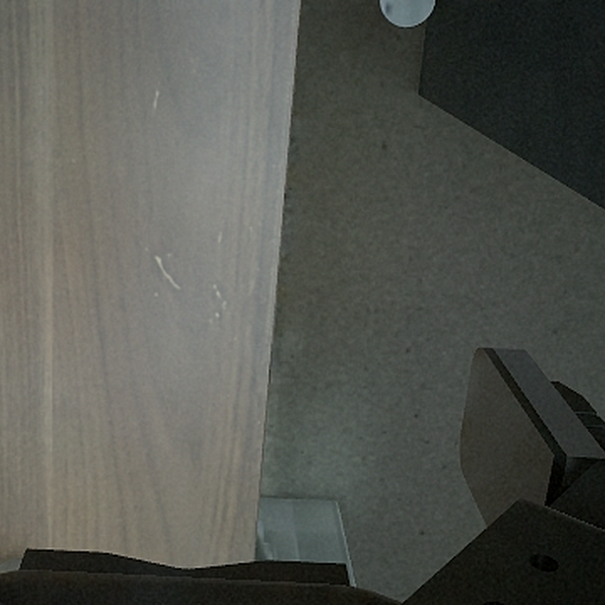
Comparing point (x=244, y=254) with point (x=204, y=496), the fingertips are nearer to point (x=244, y=254).
The planar move that aligns the end effector with point (x=64, y=535) is 8 centimeters to the left and 23 centimeters down.
For the fingertips to be even with point (x=64, y=535), the arm must advance 29 centimeters.
